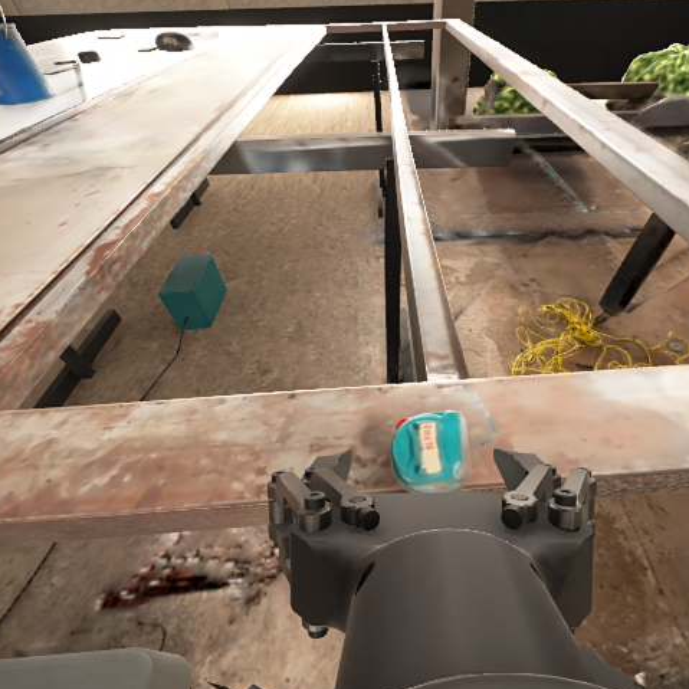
Distance from camera to the teal tape measure seen at (417, 459): does it exceed 10 centimeters? Return a boolean. true
Guess how far the spot at pixel (425, 512) is from the lens. In cm, please. A rough figure will do. 11 centimeters
Of the spot at pixel (197, 150) and the spot at pixel (272, 531), which one is farther from the camera? the spot at pixel (197, 150)
Find how much deeper the spot at pixel (229, 137) is than the spot at pixel (258, 429) in this image. In cm, please. A rough figure will do. 71 centimeters
What's the z-distance of the spot at pixel (368, 322) from the camera in cm? A rough figure will do. 187 centimeters
Is it more than 200 centimeters from the camera to the spot at pixel (532, 87)? Return a boolean. false
